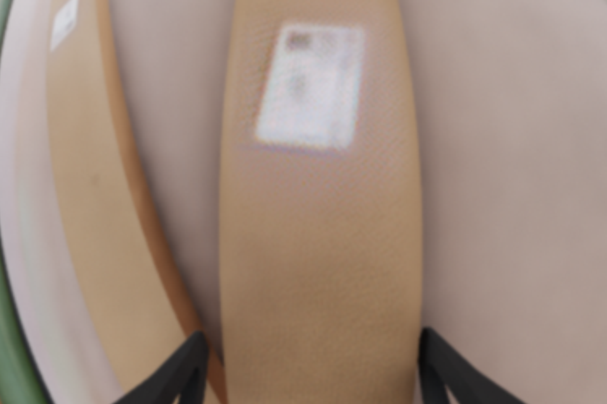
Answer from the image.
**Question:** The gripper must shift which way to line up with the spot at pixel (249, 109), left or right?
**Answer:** Easy: left.

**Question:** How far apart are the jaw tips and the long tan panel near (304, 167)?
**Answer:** That's about 6.9 cm.

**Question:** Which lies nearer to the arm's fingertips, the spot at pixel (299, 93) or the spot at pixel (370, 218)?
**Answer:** It's the spot at pixel (370, 218) that's closer.

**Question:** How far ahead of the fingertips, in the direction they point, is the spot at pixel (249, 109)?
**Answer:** That'd be 5.7 cm.

